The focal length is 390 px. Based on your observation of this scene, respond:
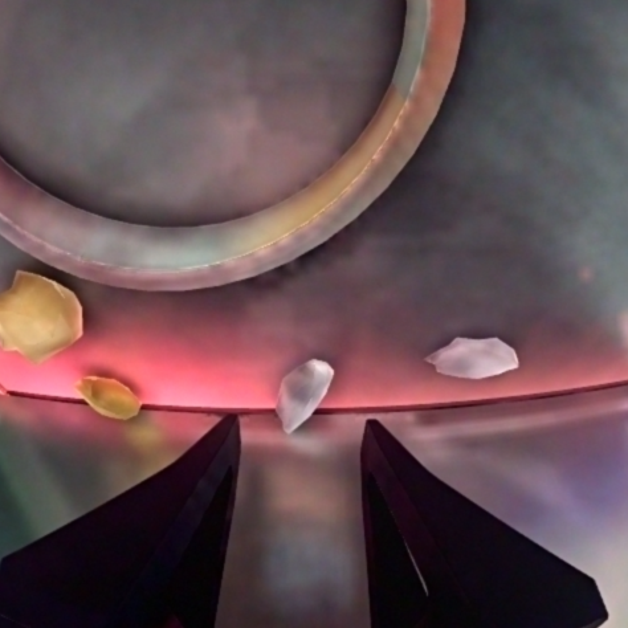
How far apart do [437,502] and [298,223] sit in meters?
0.052

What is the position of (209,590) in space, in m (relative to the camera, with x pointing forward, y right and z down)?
(0.072, -0.023, 0.065)

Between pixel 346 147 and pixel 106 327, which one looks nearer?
pixel 346 147

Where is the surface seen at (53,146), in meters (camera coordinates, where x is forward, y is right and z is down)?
(0.054, -0.047, -0.030)

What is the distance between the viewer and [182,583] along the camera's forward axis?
0.072 metres

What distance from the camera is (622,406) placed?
0.389 feet

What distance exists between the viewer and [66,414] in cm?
12.8

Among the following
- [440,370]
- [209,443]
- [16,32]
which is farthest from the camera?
[440,370]

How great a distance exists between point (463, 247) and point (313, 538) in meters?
0.090

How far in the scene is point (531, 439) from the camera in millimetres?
116

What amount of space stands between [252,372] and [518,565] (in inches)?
3.36

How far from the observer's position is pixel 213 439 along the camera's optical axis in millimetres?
83

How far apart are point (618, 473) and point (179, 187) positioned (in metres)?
0.162

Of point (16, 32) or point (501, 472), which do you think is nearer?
point (16, 32)

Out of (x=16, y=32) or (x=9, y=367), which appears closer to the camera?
(x=16, y=32)

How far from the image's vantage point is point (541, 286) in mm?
82

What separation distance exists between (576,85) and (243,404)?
0.125 metres

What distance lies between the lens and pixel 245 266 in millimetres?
62

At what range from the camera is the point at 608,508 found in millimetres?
95

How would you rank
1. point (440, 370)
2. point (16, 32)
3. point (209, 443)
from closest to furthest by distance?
point (16, 32) → point (209, 443) → point (440, 370)

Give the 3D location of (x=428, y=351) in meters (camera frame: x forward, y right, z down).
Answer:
(0.102, 0.031, 0.010)

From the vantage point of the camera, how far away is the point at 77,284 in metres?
0.081
